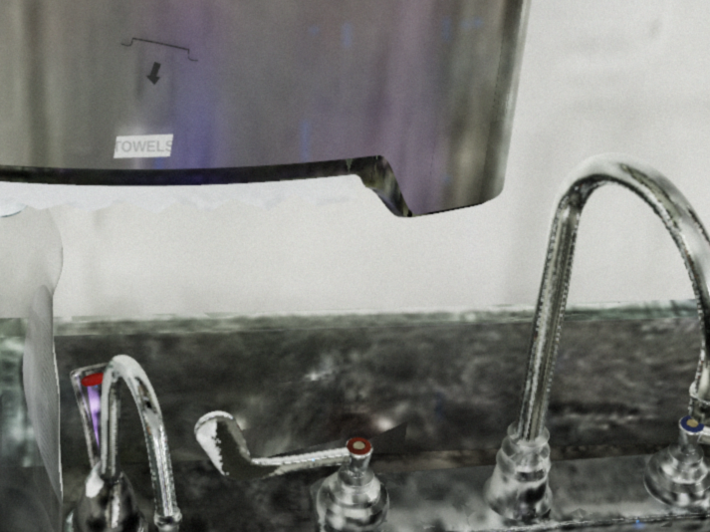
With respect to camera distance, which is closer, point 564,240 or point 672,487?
point 564,240

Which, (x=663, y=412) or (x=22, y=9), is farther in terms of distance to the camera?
(x=663, y=412)

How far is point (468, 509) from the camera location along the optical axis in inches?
54.25

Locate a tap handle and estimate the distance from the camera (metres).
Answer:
[222,437], 1.295 metres

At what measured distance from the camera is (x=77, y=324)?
52.89 inches

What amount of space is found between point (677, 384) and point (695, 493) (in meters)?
0.074

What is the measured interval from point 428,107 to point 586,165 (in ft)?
0.631

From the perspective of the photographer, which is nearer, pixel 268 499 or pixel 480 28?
pixel 480 28

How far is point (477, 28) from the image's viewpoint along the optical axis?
102.6 centimetres

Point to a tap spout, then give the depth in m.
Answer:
(616, 170), 1.189 m

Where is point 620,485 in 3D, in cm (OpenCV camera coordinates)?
(16.0, 13.2, 140.4)

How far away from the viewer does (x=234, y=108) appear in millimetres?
1015

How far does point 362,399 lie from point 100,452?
0.550ft

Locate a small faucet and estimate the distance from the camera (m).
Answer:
[119,525], 1.333 m

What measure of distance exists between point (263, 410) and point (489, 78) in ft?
1.323

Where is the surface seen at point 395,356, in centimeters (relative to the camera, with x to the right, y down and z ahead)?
(2.4, 5.3, 138.0)

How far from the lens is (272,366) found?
54.01 inches

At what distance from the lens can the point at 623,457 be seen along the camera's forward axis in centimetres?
142.4

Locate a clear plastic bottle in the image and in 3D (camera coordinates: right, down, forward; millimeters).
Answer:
[10,308], at (-178, 22, 1204)

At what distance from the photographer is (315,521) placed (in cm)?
136.4

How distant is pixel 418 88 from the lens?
1.035 m
